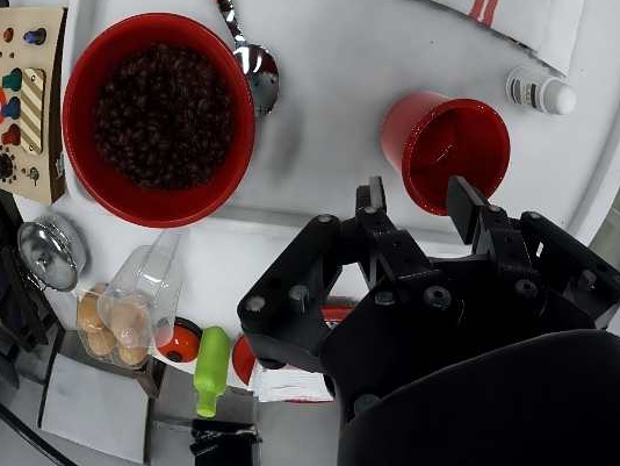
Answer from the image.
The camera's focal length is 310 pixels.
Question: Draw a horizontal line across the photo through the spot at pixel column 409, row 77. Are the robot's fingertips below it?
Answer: yes

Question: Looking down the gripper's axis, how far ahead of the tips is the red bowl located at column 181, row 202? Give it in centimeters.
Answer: 4.7

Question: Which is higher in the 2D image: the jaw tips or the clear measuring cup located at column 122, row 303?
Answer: the jaw tips

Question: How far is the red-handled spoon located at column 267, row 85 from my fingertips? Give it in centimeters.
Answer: 14.4

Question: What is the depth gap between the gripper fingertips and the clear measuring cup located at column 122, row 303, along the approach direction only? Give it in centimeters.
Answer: 1.9

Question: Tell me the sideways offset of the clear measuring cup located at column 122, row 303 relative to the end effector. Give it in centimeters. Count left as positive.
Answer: 28.3

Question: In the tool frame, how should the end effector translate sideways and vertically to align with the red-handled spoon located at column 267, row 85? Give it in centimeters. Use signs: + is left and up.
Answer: (10.2, 5.2)

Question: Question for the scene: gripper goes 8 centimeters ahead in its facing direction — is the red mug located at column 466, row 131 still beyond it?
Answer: yes

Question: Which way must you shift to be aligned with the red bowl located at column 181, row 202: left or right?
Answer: left

